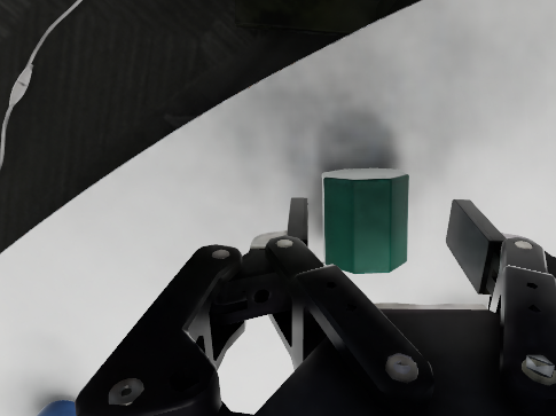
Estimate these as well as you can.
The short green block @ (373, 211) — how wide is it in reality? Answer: That'd be about 38 mm.
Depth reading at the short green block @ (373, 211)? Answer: 161 mm.
